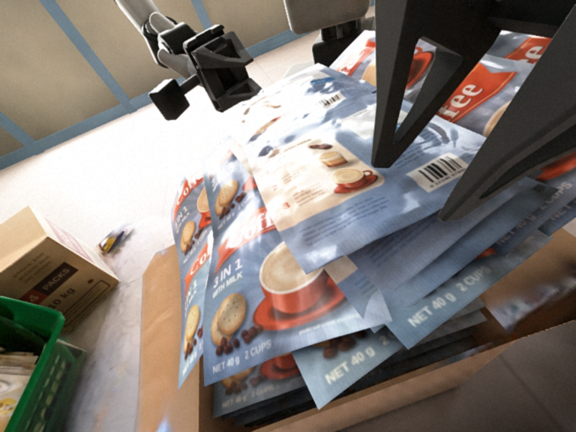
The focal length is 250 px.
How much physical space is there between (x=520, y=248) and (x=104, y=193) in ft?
4.43

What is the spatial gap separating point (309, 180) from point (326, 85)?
14.2 centimetres

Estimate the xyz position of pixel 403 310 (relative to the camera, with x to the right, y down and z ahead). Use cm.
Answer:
(5.5, 4.5, 11.8)

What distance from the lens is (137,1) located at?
1.446 feet

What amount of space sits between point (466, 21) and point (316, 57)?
0.66m

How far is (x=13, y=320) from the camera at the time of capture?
454mm

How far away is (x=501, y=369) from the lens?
0.35m

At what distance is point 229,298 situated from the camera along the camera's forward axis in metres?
0.17

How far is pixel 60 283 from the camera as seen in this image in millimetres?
592

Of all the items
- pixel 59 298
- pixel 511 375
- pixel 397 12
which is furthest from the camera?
pixel 59 298

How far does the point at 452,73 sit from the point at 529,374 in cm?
44.5

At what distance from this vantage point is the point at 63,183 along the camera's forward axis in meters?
1.32

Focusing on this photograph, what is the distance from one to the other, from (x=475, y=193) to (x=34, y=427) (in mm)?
693

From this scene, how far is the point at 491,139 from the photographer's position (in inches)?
3.12

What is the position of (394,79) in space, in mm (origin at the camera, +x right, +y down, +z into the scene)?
(46, -59, 107)

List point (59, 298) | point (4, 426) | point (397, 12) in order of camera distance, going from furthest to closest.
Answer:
point (59, 298)
point (4, 426)
point (397, 12)

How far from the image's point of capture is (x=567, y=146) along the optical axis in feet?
0.29

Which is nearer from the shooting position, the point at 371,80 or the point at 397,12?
the point at 397,12

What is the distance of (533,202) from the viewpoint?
0.14m

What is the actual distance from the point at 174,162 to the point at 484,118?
44.88 inches

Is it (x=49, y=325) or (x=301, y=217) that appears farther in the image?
(x=49, y=325)

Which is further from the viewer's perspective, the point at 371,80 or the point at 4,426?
the point at 4,426

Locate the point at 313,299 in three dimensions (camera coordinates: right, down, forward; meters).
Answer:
(0.014, 0.046, 0.137)
